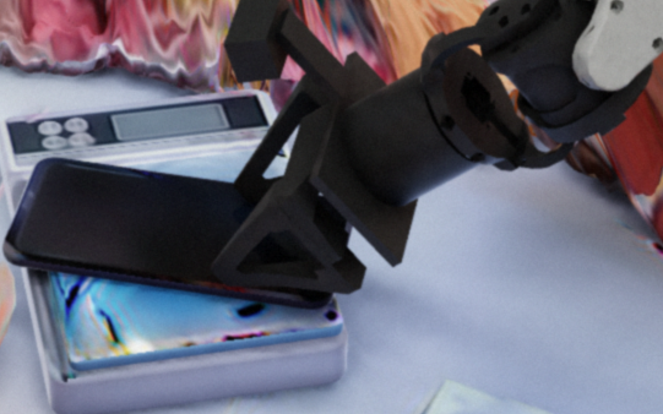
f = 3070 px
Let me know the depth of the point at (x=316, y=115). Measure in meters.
Looks like 1.54 metres.

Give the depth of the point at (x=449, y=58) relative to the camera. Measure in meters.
The point at (x=449, y=58) sits about 1.49 metres away.

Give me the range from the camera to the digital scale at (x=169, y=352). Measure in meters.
That's 1.55 metres.

